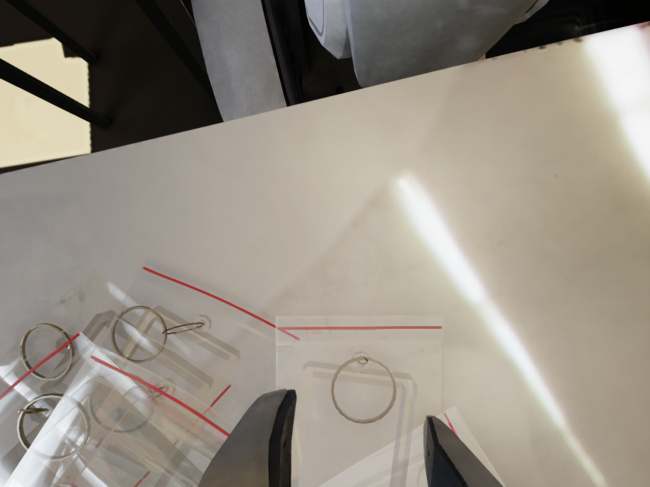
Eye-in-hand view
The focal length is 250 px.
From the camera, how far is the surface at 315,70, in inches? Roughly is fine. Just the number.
23
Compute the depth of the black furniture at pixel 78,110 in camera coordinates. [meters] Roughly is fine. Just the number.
0.72
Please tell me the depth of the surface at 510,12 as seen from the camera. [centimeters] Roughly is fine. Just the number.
20
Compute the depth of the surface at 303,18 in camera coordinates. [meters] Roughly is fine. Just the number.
0.51
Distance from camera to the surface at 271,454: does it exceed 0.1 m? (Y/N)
N
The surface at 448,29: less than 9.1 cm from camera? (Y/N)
N
